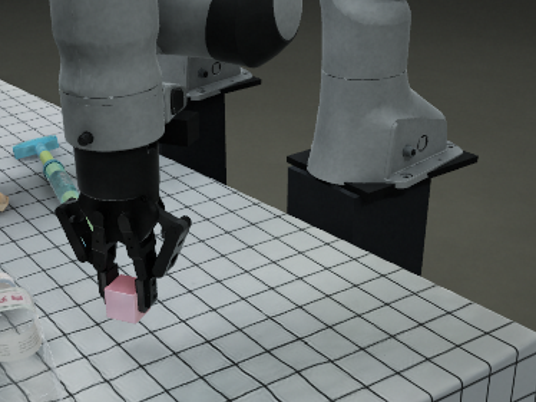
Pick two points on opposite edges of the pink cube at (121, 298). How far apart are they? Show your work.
Actual size ≈ 4.6 cm
Opposite edges: (113, 280), (133, 322)
Size in the image = √((133 - 113)² + (322 - 280)²) = 47 px
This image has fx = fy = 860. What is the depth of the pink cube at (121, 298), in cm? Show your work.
Distance = focal length · actual size / size in the image = 860 · 4.6 / 47 = 84.2 cm
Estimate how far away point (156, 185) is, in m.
0.762
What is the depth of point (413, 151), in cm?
114.7
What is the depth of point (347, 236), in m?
1.170
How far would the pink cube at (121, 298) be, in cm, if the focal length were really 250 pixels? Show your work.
Distance = focal length · actual size / size in the image = 250 · 4.6 / 47 = 24.5 cm
